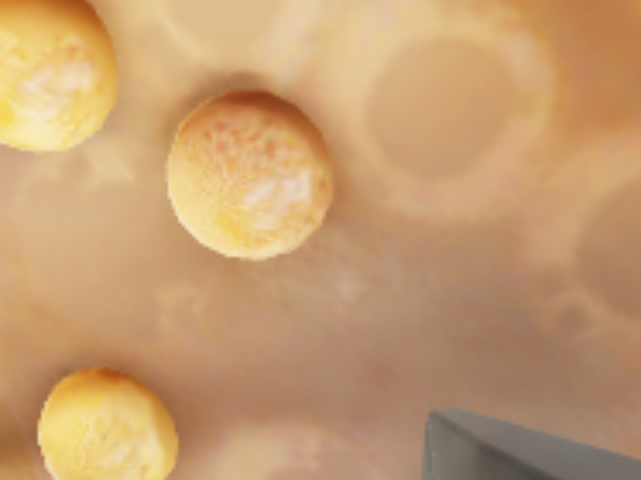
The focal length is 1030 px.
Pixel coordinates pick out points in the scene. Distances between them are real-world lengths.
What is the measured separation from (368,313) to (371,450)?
0.025 meters

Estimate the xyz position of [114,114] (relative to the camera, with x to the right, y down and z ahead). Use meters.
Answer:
(-0.033, -0.020, 0.165)

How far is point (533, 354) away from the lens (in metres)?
0.157

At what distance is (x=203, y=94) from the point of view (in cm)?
15.9

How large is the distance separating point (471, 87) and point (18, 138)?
0.069m

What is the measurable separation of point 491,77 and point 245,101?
36 mm

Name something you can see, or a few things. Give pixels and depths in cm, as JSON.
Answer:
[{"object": "fish ball", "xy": [245, 149], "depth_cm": 14.8}]

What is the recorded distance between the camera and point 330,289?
164 mm

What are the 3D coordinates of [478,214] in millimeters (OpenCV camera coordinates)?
(23, -4, 153)

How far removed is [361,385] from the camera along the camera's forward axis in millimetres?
168

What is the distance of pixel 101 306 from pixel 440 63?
7.4 centimetres

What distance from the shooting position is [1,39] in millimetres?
151

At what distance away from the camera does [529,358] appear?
15.8 centimetres

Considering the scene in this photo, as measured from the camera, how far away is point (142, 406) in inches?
7.01

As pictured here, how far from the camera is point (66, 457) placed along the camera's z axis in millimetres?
176
